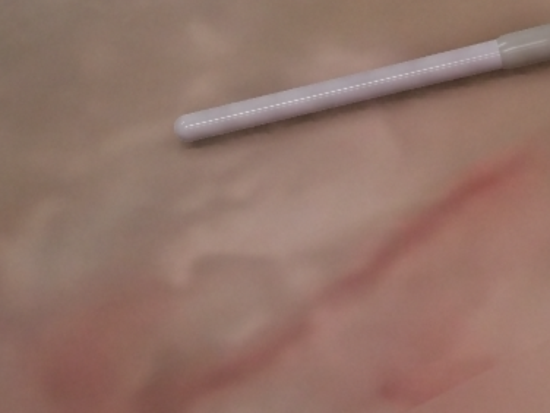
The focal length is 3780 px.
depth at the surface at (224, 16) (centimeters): 91.8
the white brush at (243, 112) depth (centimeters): 88.7
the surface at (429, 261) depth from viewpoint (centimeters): 85.5
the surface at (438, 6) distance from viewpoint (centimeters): 90.8
